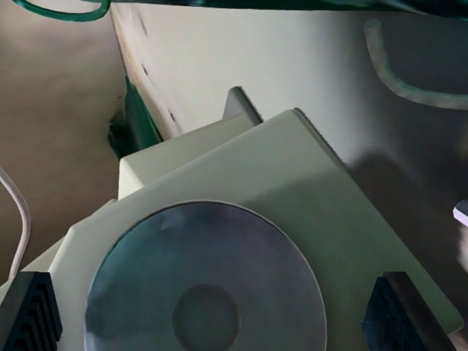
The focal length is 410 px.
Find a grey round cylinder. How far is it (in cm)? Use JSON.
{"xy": [204, 322], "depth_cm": 12.3}
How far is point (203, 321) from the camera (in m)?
0.123
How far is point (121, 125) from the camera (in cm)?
86.1
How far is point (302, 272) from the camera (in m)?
0.127
